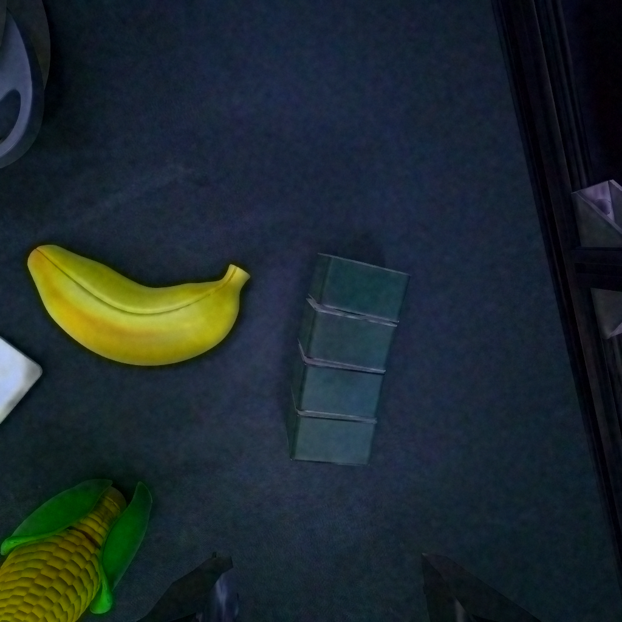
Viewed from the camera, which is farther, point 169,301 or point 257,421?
point 257,421

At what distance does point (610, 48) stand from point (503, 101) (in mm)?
45

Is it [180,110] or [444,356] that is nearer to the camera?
[180,110]

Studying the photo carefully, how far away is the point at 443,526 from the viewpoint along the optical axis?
244mm

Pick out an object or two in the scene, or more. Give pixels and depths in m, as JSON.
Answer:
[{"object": "green leaf", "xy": [68, 508], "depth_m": 0.178}, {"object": "yellow banana", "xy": [144, 327], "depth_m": 0.173}, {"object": "dark green block", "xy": [341, 291], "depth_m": 0.175}]

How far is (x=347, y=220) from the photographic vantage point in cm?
20.9

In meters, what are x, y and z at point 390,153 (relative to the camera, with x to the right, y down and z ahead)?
(0.039, -0.078, 0.206)

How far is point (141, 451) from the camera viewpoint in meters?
0.215

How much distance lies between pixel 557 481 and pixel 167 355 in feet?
0.776

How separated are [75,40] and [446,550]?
0.327m

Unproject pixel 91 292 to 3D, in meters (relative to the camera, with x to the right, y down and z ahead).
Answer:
(-0.091, -0.008, 0.171)

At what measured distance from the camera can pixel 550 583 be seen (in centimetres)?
26.1

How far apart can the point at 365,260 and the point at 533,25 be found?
0.128 metres

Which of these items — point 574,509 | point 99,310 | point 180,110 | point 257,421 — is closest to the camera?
point 99,310

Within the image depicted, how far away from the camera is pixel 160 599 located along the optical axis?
0.095m

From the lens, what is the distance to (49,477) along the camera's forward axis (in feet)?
0.693

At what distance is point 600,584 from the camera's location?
0.871 ft

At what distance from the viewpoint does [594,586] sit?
265 millimetres
